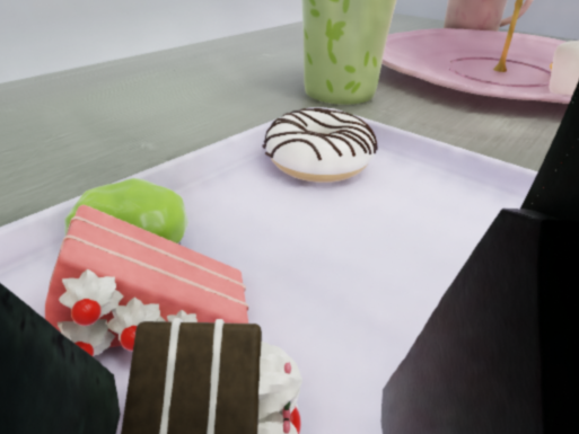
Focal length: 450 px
**Distance the end effector must still advance to draw level with the green mug at pixel (353, 60)? (Unit: inches)**
10.7

**how much do we shift the wrist sideways to center the fingers on the green mug at pixel (353, 60)
(Unit: inches) Count right as positive.**
2.5

**point (281, 91) relative to the jaws, all three axes please
(Unit: inches) Count right and down and forward as positive.**
0.2, -4.3, 12.7

**Would you say point (151, 173) is left or right of the gripper?**
left

